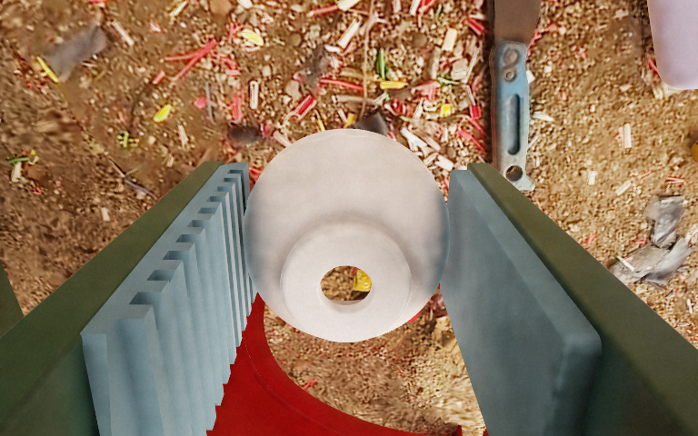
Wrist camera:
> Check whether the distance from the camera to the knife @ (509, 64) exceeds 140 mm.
yes
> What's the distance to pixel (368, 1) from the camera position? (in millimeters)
approximately 331 mm
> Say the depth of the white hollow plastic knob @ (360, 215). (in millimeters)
approximately 67 mm
